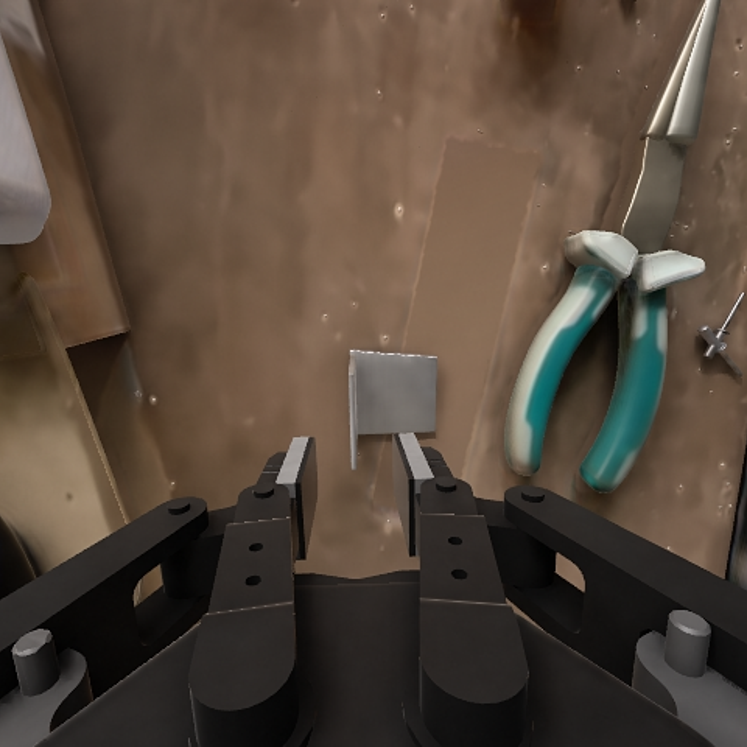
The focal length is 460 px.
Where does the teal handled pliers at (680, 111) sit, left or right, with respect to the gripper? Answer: Right, judging by the image.
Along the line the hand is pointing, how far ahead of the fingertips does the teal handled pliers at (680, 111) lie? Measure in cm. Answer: Something like 5 cm.
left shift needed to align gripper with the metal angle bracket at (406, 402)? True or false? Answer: False
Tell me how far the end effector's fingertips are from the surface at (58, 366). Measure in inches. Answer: The surface at (58, 366) is 4 in away.
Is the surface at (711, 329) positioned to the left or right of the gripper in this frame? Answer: Right!
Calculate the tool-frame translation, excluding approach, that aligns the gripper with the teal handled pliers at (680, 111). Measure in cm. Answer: You'd move 12 cm to the right and 12 cm up.
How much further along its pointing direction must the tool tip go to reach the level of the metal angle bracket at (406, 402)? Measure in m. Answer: Close to 0.07 m.
